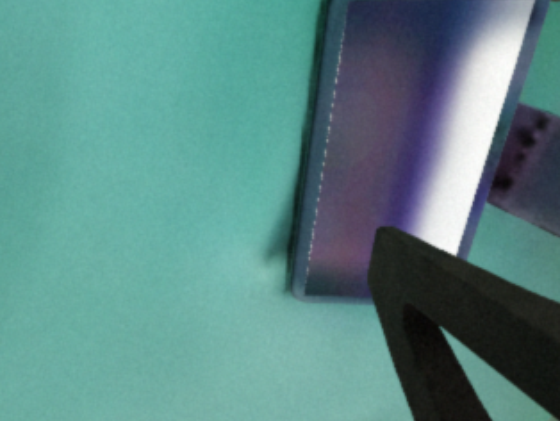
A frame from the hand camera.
How far off is the point at [141, 363] from whoever took this picture? Answer: 29.1 cm
How far off is the dark phone stand at pixel [539, 165] from whoever took this picture? Answer: 29.6 cm
How far off is the point at [311, 222] from whoever took this picture? Answer: 30.1 cm
How far off is the point at [334, 148] from whoever took this picture? Answer: 27.8 cm
How far off is the point at [238, 177] from whoever took this picture? Answer: 26.6 cm
How far off is the point at [432, 377] from whoever took this picture? Answer: 11.3 cm
Estimate depth: the point at [459, 416]. Answer: 11.0 cm
Please compute the straight-line distance between the point at [334, 148] and the dark phone stand at pixel [539, 165]. Answer: 8.8 cm
